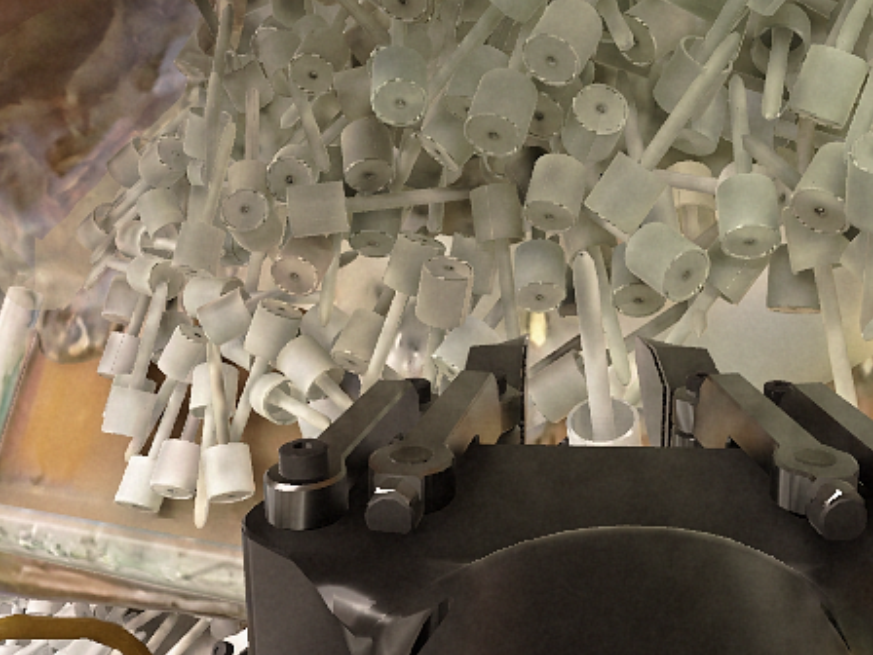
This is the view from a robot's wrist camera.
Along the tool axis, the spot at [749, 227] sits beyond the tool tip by 8 centimeters.
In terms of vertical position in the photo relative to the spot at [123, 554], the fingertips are further up.
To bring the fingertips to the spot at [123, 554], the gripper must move 20 centimeters left, 15 centimeters down and 17 centimeters forward.
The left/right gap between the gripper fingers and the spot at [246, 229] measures 13 centimeters left.
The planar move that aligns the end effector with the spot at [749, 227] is 5 centimeters right and 2 centimeters up.
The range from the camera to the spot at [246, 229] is 39 centimeters.
